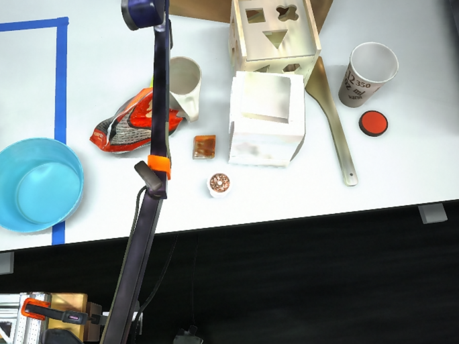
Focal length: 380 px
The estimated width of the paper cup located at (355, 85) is 8.3 cm.
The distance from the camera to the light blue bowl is 70.7 cm.
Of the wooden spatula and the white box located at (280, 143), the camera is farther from the wooden spatula.
